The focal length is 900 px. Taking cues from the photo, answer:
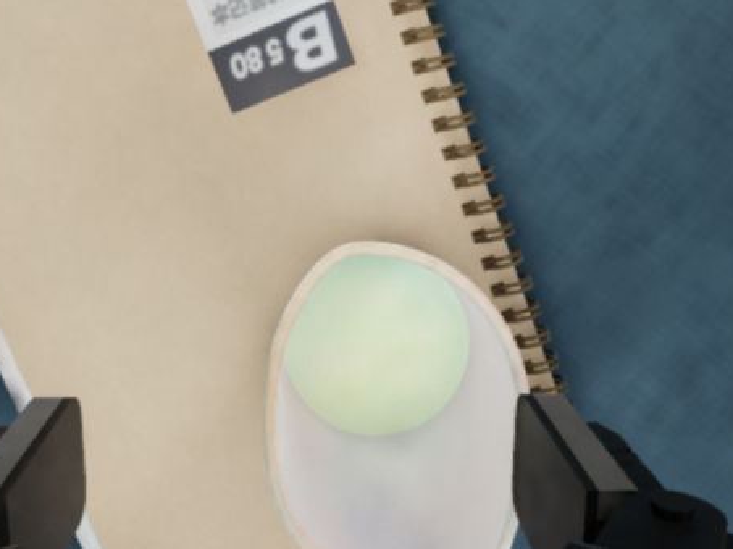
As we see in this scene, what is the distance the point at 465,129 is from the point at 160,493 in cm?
14.0

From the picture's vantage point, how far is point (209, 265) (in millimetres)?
255

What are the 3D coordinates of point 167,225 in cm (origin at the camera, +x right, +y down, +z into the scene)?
(-5.6, -1.4, 25.2)

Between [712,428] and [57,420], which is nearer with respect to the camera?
[57,420]

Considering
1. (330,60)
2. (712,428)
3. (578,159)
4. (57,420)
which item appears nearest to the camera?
(57,420)

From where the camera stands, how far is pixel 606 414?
28.4 cm

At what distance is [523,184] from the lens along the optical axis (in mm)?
265

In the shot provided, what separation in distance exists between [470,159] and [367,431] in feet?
0.27

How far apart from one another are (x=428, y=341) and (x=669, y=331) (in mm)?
77

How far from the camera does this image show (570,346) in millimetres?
278

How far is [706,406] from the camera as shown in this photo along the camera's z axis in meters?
0.28

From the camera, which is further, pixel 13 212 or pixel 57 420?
pixel 13 212

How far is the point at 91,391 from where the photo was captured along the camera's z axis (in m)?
0.26

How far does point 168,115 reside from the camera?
24.5cm

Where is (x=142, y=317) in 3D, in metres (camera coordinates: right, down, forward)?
(-0.065, 0.012, 0.257)

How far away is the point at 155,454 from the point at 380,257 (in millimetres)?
90

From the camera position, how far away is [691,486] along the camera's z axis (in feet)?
0.95
